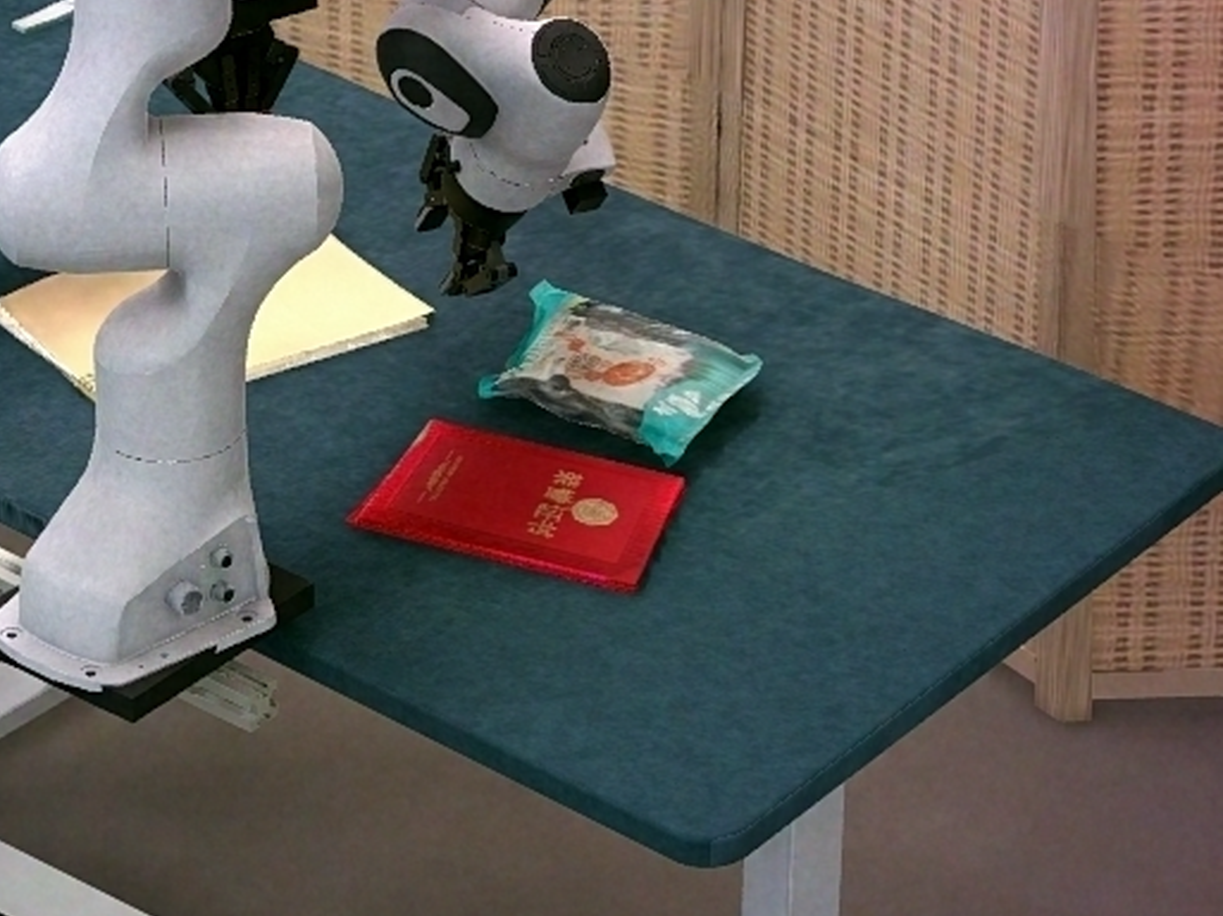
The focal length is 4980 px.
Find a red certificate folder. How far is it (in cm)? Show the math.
Location: (611, 533)
Edges: (388, 470), (659, 536)
Apparent size = √((659 − 388)² + (536 − 470)²) = 279 px
Real size ≈ 23.0 cm
Depth = focal length × real size ÷ apparent size = 4980 × 23.0 ÷ 279 = 410.5 cm
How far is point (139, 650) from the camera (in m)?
3.65
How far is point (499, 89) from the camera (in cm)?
382.0
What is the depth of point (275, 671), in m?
5.05
